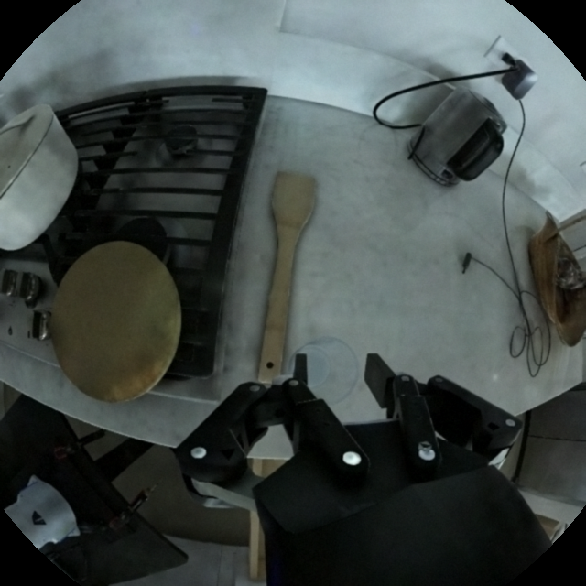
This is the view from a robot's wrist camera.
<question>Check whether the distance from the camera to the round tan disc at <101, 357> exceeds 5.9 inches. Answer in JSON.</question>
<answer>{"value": true}</answer>
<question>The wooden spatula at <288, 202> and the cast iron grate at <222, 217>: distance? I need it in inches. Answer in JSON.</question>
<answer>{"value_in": 4.2}</answer>
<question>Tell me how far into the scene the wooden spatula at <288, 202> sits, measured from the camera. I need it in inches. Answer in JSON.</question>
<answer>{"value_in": 13.2}</answer>
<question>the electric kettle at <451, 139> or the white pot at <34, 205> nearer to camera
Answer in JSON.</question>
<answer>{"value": "white pot"}</answer>
